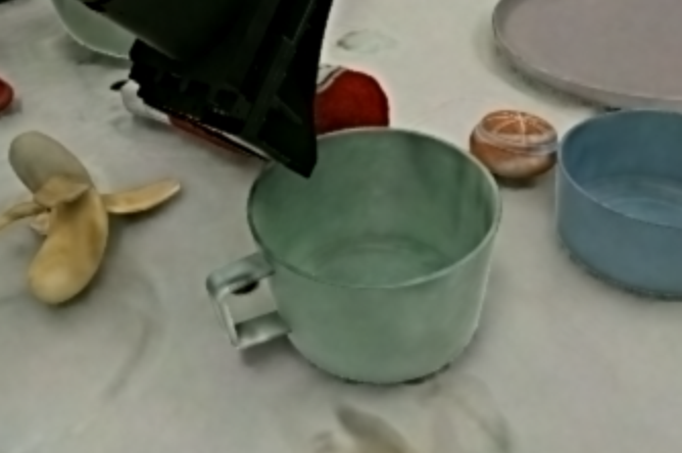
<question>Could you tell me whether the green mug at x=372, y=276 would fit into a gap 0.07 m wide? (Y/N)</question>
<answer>N</answer>
